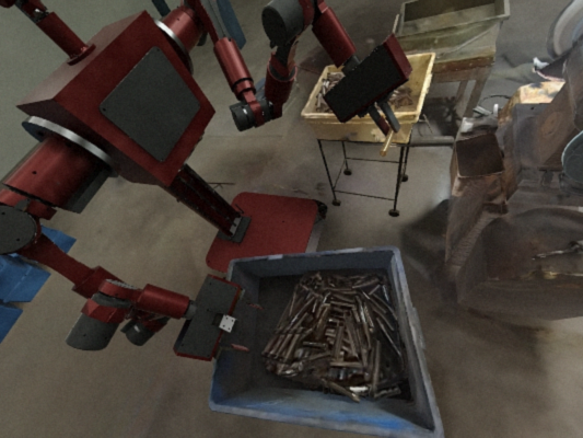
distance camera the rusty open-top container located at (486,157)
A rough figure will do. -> about 80 centimetres
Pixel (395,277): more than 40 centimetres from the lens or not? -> yes
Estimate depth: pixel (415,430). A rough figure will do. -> about 38 centimetres
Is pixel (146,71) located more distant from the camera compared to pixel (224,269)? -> no
